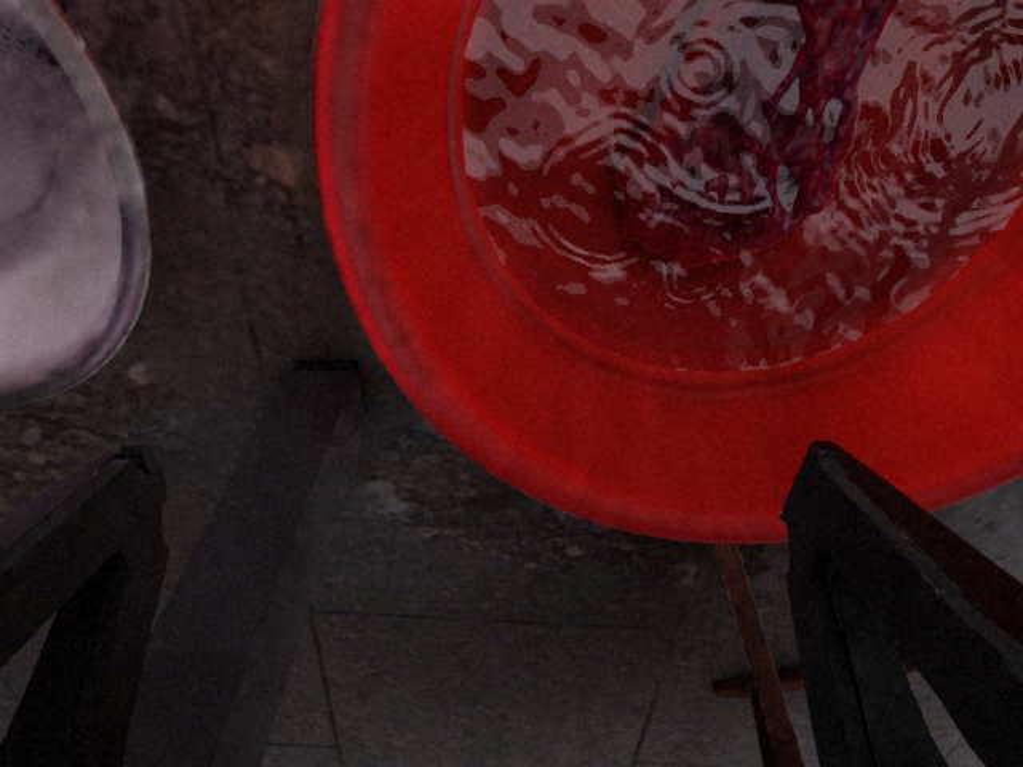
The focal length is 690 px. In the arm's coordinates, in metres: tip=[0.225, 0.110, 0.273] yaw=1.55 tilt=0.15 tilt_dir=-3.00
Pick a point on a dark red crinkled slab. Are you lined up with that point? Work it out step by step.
Dark red crinkled slab: at (835, 29)
Spot straight below the gripper: (516, 44)
Gap right in the picture ≈ 0.168 m
Gap up in the picture ≈ 0.008 m
Picture right, in the arm's axes = (cos(yaw), sin(yaw)) = (cos(1.55), sin(1.55)) = (0.021, 1.000)
Picture up, in the arm's axes = (-sin(yaw), cos(yaw)) = (-1.000, 0.021)
Move = gap right × picture right + gap up × picture up = 0.168 × (0.021, 1.000) + 0.008 × (-1.000, 0.021) = (-0.004, 0.168) m
New position = tip + move = (0.225, 0.110) + (-0.004, 0.168) = (0.221, 0.278) m
Length of the move = √((-0.004)² + 0.168²) = 0.168 m
Lined up (within 0.02 m)? 0.168 ≥ 0.02, so no
